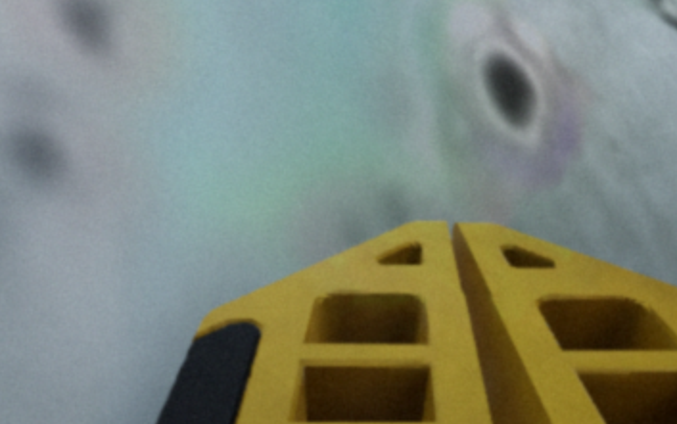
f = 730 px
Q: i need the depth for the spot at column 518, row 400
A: Looking through the camera, the spot at column 518, row 400 is about 6.5 cm away.
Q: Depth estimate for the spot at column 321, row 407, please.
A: As far as I can tell, the spot at column 321, row 407 is 6.8 cm from the camera.
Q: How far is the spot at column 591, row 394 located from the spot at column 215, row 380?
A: The spot at column 215, row 380 lies at a distance from the spot at column 591, row 394 of about 3.2 cm.
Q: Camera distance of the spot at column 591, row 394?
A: From the lens, the spot at column 591, row 394 is about 6.4 cm away.
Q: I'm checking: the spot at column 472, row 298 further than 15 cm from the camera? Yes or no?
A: no
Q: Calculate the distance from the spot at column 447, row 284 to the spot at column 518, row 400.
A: The Euclidean distance from the spot at column 447, row 284 to the spot at column 518, row 400 measures 1.5 cm.
